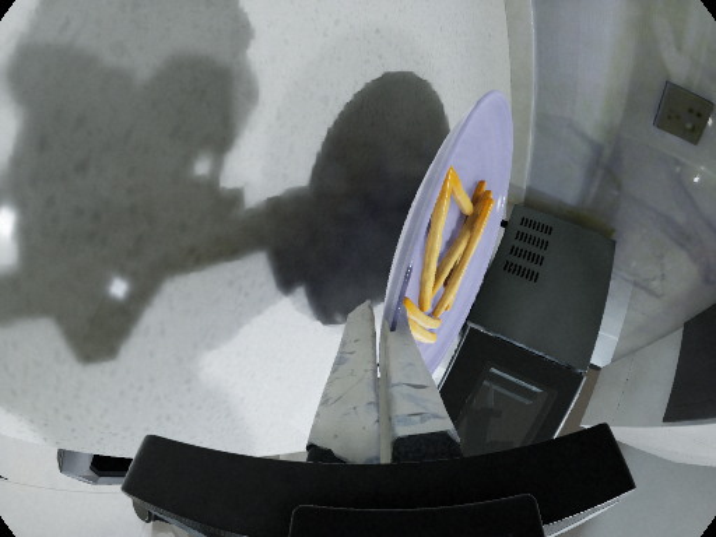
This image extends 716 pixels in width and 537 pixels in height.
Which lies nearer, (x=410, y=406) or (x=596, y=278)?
(x=410, y=406)

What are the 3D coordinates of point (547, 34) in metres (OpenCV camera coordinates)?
(0.279, -0.345, 0.282)

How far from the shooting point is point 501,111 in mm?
145

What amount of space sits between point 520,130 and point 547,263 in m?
0.27

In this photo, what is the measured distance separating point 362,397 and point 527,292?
0.56m

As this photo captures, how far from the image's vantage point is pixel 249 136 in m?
0.10

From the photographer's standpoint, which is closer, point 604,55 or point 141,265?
point 141,265

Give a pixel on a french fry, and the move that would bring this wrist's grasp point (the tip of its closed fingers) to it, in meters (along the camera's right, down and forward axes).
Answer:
(434, 248), offset (0.027, -0.029, 0.025)

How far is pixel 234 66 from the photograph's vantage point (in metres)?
0.08

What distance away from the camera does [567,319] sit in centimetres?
47.1

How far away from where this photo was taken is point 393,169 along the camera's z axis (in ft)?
0.63

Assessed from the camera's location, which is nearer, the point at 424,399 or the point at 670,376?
the point at 424,399

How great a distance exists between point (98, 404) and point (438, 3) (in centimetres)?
31.2

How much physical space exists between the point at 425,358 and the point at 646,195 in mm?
578

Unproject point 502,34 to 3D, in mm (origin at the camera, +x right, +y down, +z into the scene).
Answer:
(203, -328, 295)

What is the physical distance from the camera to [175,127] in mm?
77

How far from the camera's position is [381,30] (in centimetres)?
13.0

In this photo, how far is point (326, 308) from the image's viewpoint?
18.5 centimetres
